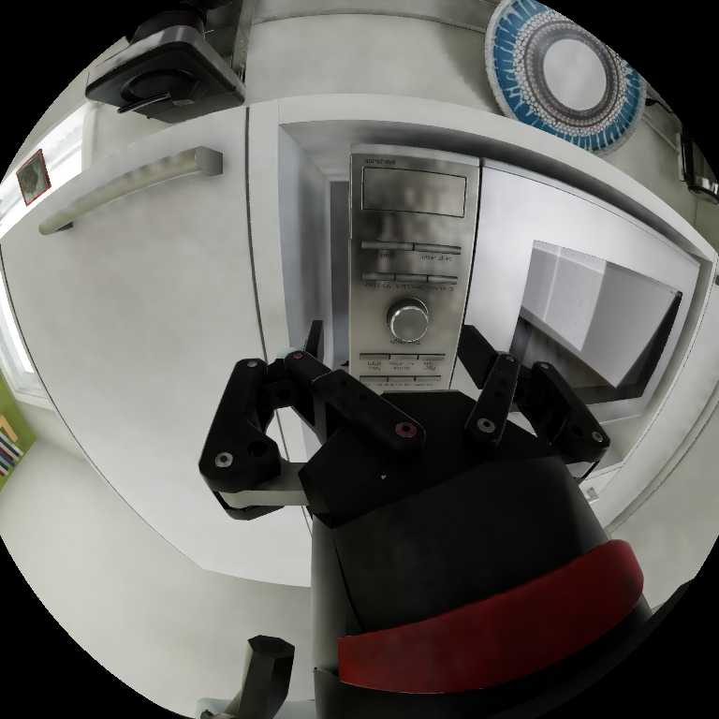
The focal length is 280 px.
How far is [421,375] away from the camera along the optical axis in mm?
223

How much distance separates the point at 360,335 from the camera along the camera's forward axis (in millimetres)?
203

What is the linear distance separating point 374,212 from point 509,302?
12.2cm

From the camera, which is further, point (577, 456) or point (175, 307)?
point (175, 307)

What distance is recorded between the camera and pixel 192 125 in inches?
4.20

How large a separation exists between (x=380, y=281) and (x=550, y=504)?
6.63 inches

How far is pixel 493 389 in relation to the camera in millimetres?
90

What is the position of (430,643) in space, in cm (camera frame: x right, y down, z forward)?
(0.9, 3.4, 2.0)

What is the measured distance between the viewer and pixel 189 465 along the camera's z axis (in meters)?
0.270

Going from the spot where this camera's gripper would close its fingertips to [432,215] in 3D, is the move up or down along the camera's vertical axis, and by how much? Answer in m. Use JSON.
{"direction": "up", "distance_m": 0.074}

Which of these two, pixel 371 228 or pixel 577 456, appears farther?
pixel 371 228

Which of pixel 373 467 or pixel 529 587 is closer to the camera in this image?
pixel 529 587

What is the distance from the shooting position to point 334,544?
44 millimetres

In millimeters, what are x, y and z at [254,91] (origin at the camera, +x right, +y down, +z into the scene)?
(-202, -515, 321)

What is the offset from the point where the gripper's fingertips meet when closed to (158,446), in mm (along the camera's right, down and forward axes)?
(-257, 122, 86)

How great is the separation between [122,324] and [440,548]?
0.266m

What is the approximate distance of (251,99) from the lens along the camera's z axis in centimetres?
33.1

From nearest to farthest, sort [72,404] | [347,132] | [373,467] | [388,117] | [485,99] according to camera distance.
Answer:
[373,467]
[388,117]
[347,132]
[72,404]
[485,99]

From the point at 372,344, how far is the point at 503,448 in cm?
14.3

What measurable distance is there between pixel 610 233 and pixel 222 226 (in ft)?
1.010

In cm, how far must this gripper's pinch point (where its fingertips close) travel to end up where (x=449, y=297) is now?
5.5

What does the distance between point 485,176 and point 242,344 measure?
20.8cm

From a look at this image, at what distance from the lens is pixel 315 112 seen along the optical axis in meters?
0.113

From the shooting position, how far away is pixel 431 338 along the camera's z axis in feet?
0.673

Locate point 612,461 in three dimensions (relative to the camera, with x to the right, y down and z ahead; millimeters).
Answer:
(467, 187, 331)

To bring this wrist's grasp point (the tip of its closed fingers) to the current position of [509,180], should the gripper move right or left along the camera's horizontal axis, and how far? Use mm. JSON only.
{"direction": "right", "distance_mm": 83}

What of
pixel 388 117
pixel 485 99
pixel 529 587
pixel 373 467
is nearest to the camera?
pixel 529 587
